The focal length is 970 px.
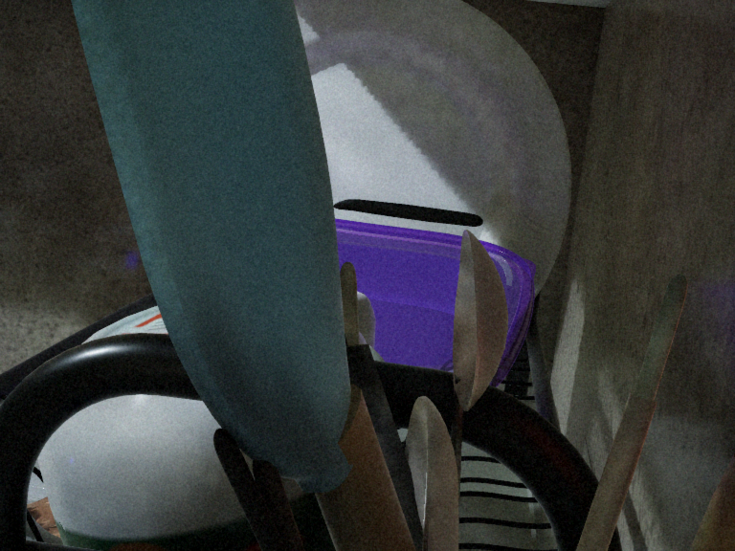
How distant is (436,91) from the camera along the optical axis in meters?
0.641

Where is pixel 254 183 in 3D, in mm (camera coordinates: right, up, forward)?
(-16, 13, 134)

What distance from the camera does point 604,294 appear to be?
0.660 metres

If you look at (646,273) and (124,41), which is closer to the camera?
(124,41)

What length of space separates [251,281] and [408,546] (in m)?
0.058

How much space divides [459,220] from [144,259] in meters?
0.522

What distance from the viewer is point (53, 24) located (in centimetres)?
109.4

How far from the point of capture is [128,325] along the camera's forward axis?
33.7 cm

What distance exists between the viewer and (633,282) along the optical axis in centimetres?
53.1

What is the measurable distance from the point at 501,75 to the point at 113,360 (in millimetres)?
432

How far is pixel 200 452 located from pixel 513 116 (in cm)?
40.4

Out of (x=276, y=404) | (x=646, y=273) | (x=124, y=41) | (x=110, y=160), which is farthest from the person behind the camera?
(x=110, y=160)

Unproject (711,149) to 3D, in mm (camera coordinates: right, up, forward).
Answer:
(130, 48, 369)

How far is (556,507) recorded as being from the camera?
23.8 cm

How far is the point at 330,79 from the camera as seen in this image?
64.9cm

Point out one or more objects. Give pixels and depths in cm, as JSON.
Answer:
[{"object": "dark chopstick", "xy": [264, 523], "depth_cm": 13.0}, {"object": "light brown utensil", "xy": [481, 338], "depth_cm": 20.9}, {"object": "teal spatula", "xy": [214, 170], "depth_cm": 12.5}, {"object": "long slim utensil", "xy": [663, 334], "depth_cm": 18.9}]

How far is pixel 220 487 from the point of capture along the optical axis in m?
0.274

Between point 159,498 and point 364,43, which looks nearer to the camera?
point 159,498
